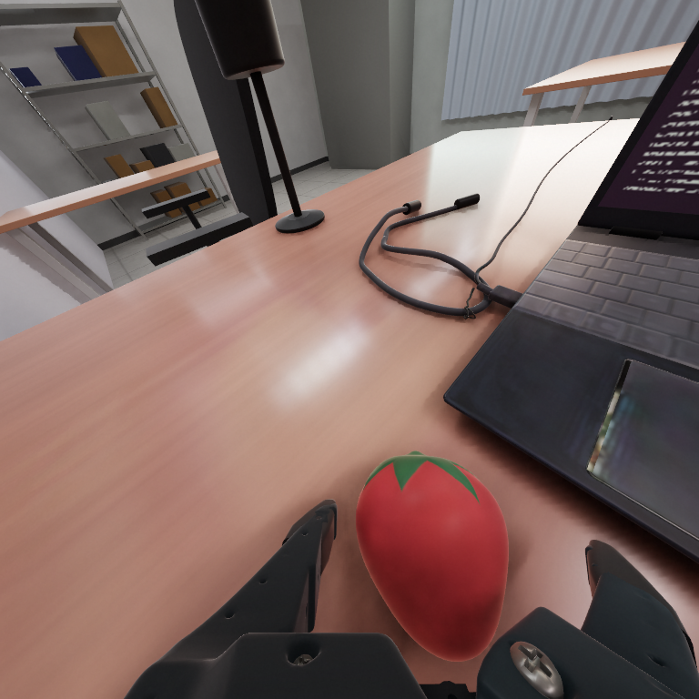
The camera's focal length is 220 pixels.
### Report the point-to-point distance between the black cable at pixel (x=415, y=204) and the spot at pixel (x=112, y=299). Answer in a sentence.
The Euclidean distance from the black cable at pixel (x=415, y=204) to the spot at pixel (x=112, y=299) measures 45.9 cm.

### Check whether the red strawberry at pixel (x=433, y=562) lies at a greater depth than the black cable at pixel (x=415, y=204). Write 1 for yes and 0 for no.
0

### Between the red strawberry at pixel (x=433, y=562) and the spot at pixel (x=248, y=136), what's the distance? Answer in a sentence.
The 3D distance between the red strawberry at pixel (x=433, y=562) and the spot at pixel (x=248, y=136) comes to 86.1 cm.

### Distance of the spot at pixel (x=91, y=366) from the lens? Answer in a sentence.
Relative to the camera, the spot at pixel (x=91, y=366) sits at a depth of 22.3 cm.

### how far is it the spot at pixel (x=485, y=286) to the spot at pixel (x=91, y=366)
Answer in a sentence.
A string stretched from the spot at pixel (x=485, y=286) to the spot at pixel (x=91, y=366) would measure 38.3 cm.

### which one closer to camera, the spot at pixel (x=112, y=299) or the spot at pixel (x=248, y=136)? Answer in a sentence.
Looking at the spot at pixel (x=112, y=299) and the spot at pixel (x=248, y=136), the camera sits closer to the spot at pixel (x=112, y=299).

